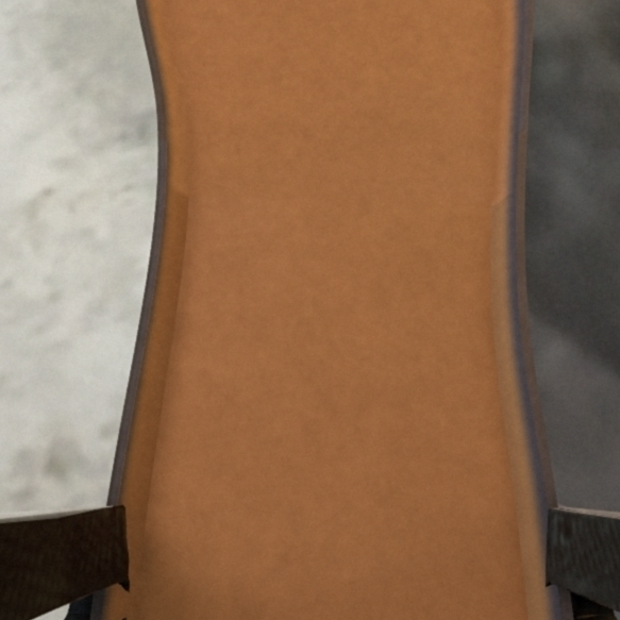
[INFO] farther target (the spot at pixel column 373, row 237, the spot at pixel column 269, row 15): The spot at pixel column 269, row 15.
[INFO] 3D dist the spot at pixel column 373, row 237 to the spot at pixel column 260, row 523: 4.7 centimetres.
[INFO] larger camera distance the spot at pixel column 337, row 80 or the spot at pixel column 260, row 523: The spot at pixel column 337, row 80.
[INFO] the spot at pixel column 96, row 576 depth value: 7.1 centimetres.
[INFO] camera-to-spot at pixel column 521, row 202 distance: 9.8 centimetres.
